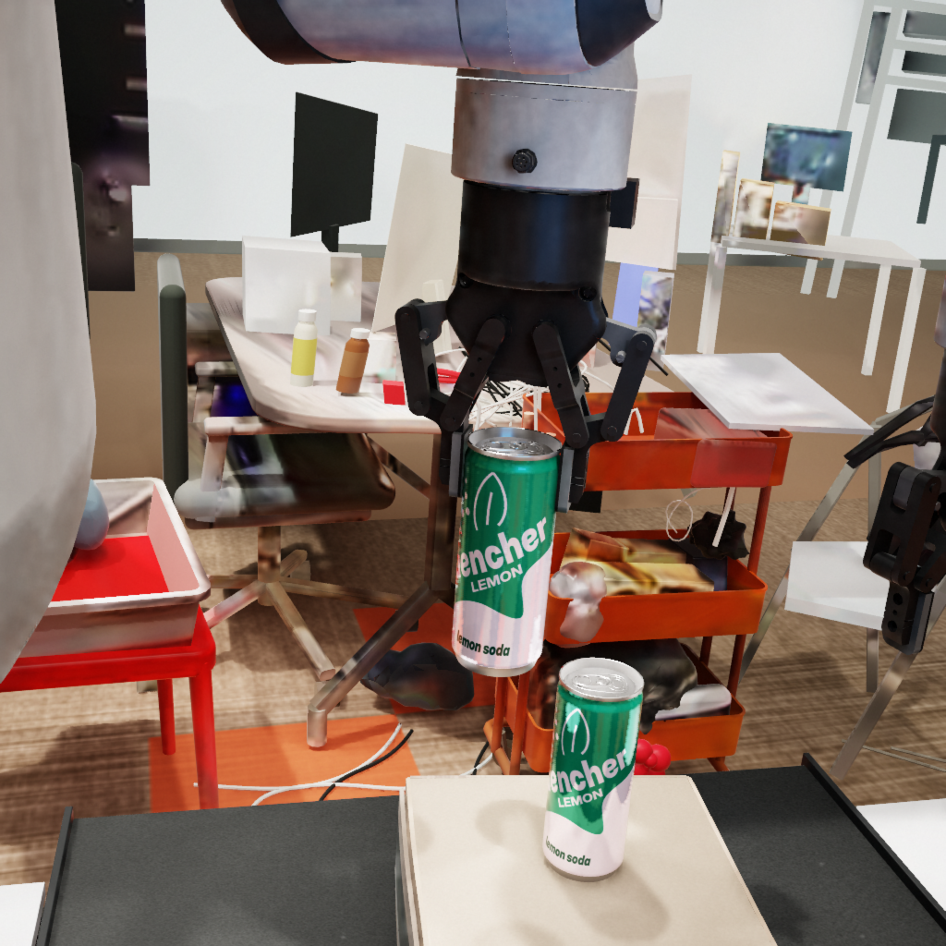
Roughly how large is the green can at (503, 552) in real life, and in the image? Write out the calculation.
Real size ~ 13.9 cm
Edge pixels: (493, 676), (515, 427)
Size in pixels = sqrt((515 - 493)**2 + (676 - 427)**2) = 250 px
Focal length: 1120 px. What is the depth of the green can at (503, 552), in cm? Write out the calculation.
Distance = focal length * real size / size in pixels = 1120 * 13.9 / 250 = 62.3 cm
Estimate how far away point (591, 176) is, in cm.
52.2
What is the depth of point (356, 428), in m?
1.914
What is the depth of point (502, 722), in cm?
204.7
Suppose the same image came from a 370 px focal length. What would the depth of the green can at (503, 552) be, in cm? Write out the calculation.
Distance = focal length * real size / size in pixels = 370 * 13.9 / 250 = 20.6 cm
